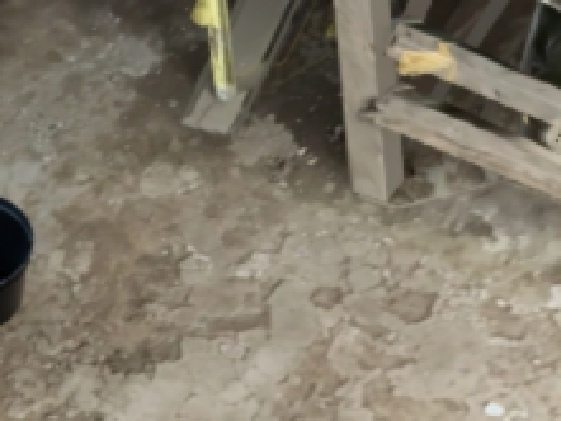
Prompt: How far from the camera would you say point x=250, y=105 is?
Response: about 451 centimetres

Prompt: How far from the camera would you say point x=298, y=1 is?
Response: about 462 centimetres

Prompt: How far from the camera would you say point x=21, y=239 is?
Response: about 431 centimetres

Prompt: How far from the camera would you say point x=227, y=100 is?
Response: about 450 centimetres

